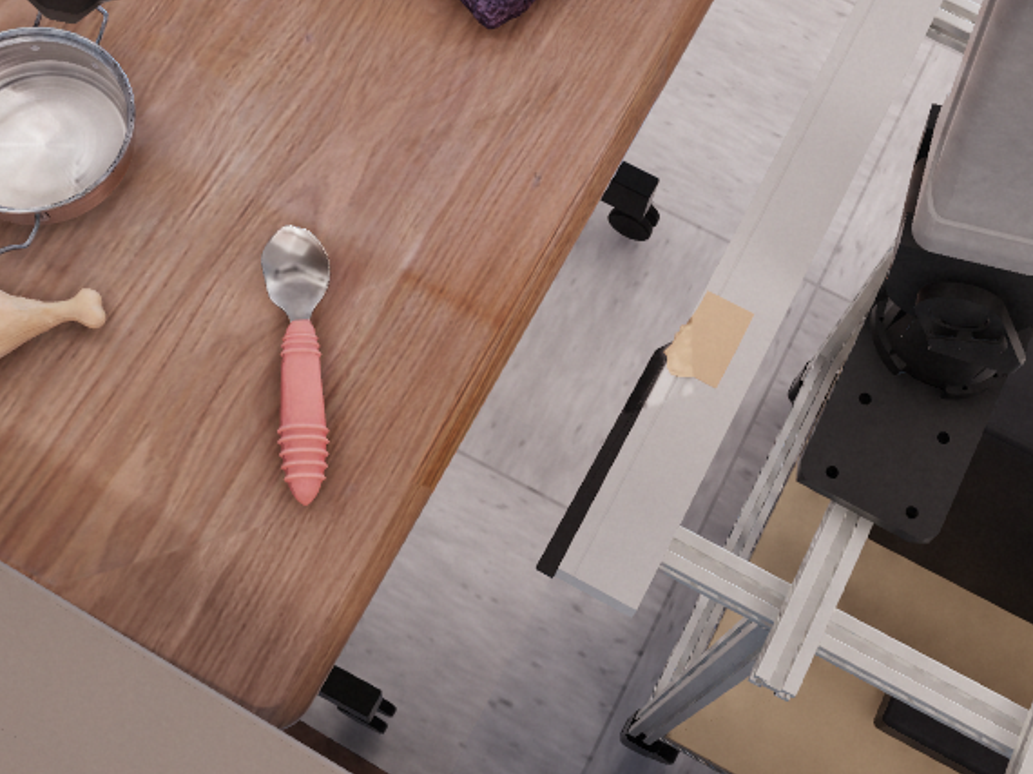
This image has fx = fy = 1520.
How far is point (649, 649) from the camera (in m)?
1.307
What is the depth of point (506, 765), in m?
1.265
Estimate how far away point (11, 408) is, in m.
0.703
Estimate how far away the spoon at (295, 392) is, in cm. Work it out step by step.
Actual span ~ 13.3 cm
Edge pixels: (295, 227), (295, 496)
Span in pixels = 496 - 227 = 269 px
Depth = focal length * actual span / span in pixels = 1520 * 13.3 / 269 = 75.2 cm
